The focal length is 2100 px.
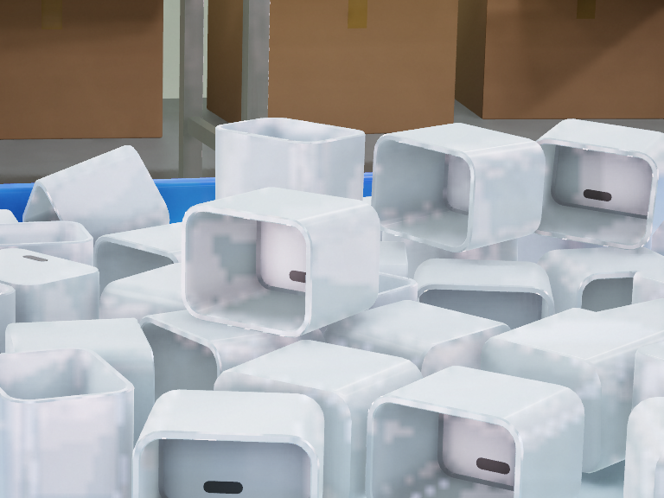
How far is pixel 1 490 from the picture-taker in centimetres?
44.8

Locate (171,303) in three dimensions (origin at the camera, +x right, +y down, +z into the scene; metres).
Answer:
(-0.041, 0.014, 0.541)

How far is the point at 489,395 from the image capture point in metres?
0.46

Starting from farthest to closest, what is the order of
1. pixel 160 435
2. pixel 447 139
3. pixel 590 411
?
pixel 447 139 > pixel 590 411 > pixel 160 435

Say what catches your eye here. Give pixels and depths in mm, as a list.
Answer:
- casing (283, 284): 538 mm

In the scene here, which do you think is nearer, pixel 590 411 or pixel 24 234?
pixel 590 411

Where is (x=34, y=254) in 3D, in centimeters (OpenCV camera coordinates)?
(-8.1, 0.2, 57.0)

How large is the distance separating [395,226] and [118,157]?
0.298 ft

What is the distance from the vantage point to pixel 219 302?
525 mm

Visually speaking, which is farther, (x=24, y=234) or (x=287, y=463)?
(x=24, y=234)

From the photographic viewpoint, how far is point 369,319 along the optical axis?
52.2 centimetres

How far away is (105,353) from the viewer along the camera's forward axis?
1.602 feet

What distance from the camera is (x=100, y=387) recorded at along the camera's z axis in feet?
1.54

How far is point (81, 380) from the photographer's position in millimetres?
480

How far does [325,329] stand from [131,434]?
96mm

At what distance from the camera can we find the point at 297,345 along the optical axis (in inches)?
19.57

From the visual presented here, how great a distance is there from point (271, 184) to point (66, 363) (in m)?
0.13

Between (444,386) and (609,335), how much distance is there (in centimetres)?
6.0
